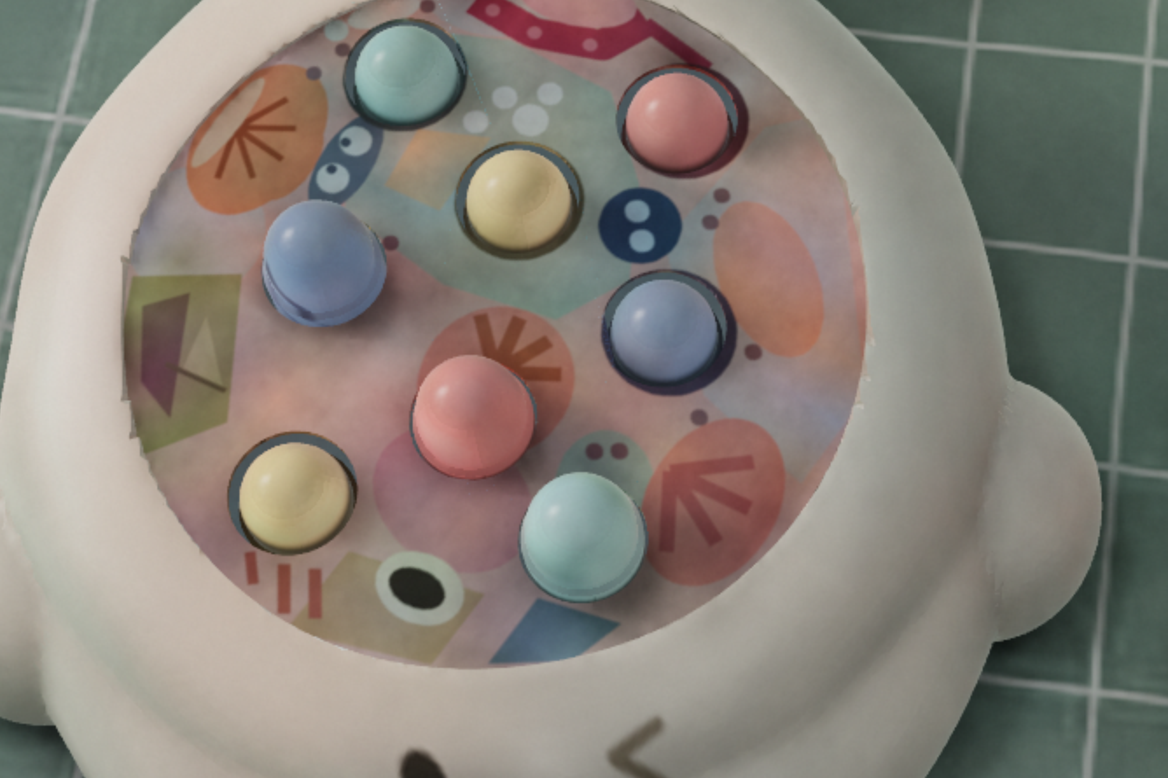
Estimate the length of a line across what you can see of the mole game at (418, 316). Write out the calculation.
Real size ≈ 20.5 cm
Endpoints: (123, 80), (947, 739)
Apparent size = √((947 − 123)² + (739 − 80)²) = 1055 px
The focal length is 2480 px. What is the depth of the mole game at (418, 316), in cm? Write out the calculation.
Distance from the camera = focal length × real size ÷ apparent size = 2480 × 20.5 ÷ 1055 = 48.2 cm
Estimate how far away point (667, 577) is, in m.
0.450
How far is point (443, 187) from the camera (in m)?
0.480
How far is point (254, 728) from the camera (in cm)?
44.3
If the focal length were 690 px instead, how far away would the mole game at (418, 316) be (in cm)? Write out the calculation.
Distance from the camera = focal length × real size ÷ apparent size = 690 × 20.5 ÷ 1055 = 13.4 cm
